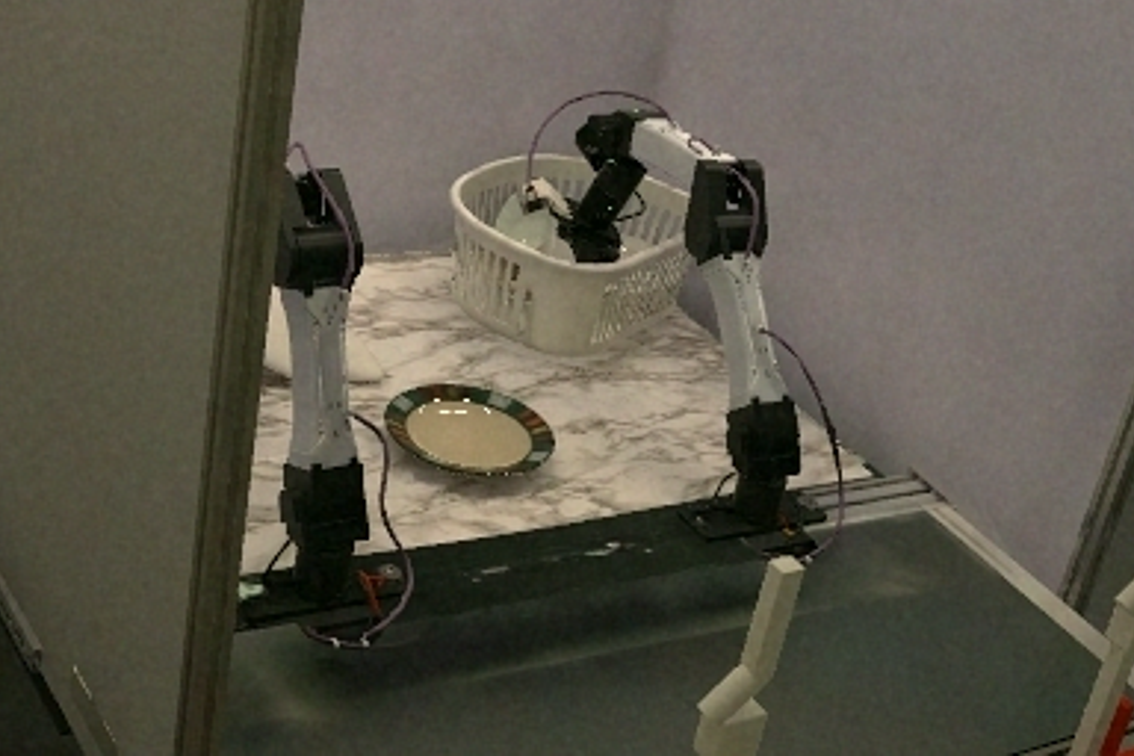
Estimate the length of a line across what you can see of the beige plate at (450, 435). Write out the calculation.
Physical size ≈ 22.0 cm
Edge pixels: (387, 429), (552, 429)
Apparent size = 552 - 387 = 165 px
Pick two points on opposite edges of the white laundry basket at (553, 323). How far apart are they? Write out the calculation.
Physical size ≈ 36.4 cm
Edge pixels: (455, 241), (684, 280)
Apparent size = sqrt((684 - 455)^2 + (280 - 241)^2) = 232 px
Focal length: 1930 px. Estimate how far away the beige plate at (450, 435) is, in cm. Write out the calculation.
Depth = focal length * physical size / apparent size = 1930 * 22.0 / 165 = 257.3 cm
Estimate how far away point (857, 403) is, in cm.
275.2
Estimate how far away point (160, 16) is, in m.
1.57
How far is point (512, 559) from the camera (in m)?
2.26
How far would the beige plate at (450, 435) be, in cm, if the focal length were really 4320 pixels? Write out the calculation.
Depth = focal length * physical size / apparent size = 4320 * 22.0 / 165 = 576.0 cm
